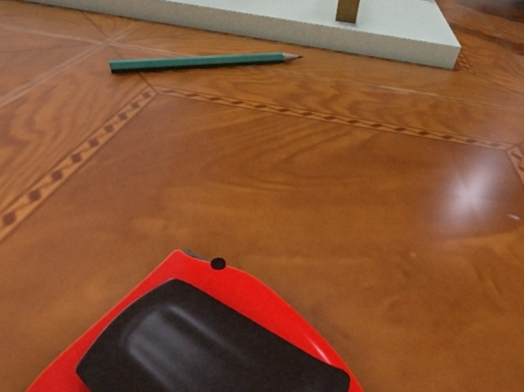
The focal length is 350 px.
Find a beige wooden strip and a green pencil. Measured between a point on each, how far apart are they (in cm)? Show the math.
Beige wooden strip: pixel (344, 3), depth ~ 34.4 cm
Green pencil: pixel (157, 65), depth ~ 27.1 cm
Gap across the image ~ 18.1 cm
Depth gap = 34.4 - 27.1 = 7.3 cm
Total distance = sqrt(gap across the image**2 + depth gap**2) = sqrt(18.1**2 + 7.3**2) = 19.5 cm
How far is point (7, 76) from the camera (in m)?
0.245
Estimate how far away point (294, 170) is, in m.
0.201
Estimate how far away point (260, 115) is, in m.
0.243
